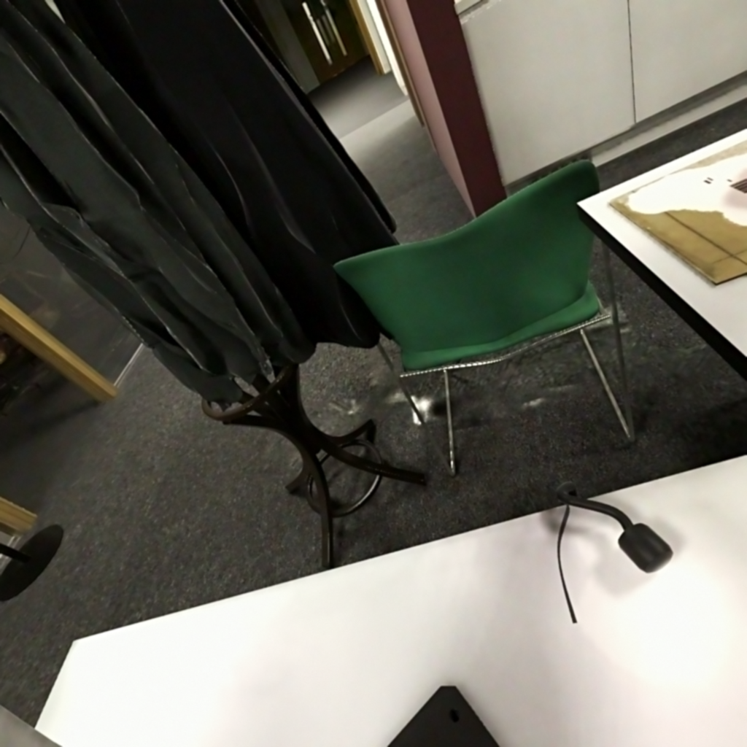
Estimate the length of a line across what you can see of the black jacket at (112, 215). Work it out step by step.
Actual span ≈ 24.0 cm
Opposite edges: (59, 262), (180, 156)
Span in the image = √((180 - 59)² + (262 - 156)²) = 161 px
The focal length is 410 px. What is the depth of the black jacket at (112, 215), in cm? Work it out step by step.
Depth = focal length · actual span / span in the image = 410 · 24.0 / 161 = 61.1 cm
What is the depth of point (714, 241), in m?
0.405
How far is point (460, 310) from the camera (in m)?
0.790
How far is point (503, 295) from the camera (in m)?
0.764
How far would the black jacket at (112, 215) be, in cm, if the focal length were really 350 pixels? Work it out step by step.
Depth = focal length · actual span / span in the image = 350 · 24.0 / 161 = 52.2 cm
